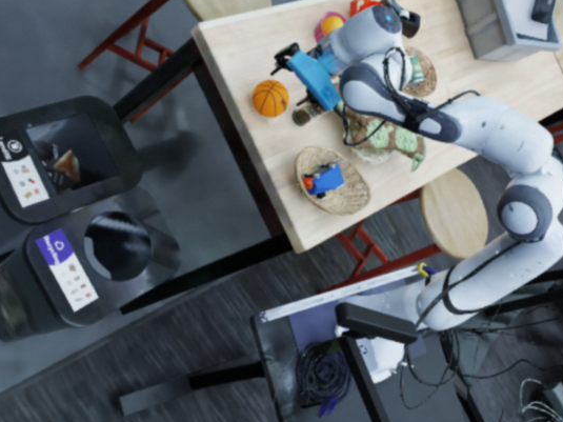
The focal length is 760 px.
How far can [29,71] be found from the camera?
2.594 metres

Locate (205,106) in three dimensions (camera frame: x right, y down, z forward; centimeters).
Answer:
(-30.3, -41.7, 302.4)

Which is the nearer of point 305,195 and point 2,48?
point 305,195

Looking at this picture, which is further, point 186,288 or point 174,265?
point 186,288

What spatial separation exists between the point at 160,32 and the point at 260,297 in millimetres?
1116

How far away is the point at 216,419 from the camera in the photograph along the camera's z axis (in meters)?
2.658

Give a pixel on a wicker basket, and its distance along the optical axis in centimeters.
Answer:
[332,197], 187.7 centimeters

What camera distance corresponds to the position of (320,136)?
1924 millimetres

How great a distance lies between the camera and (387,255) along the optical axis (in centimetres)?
343.2

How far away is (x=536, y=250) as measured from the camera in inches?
58.55

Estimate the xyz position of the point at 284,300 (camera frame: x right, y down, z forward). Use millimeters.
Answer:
(13, 355, 2994)

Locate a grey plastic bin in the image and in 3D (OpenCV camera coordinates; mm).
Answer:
(491, 20), at (661, -598, 2375)

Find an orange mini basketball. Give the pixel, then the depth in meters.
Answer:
(265, 101), 1.753 meters

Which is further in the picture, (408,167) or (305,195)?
(408,167)

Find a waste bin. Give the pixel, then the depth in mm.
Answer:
(85, 265), 1927 mm

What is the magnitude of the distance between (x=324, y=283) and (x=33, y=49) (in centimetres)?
145.0

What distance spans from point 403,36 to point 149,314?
1253 millimetres

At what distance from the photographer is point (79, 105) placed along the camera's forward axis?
205.2 cm

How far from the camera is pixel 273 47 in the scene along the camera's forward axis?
190.9 cm

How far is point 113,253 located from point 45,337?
0.355 metres

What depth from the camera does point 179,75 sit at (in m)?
1.940
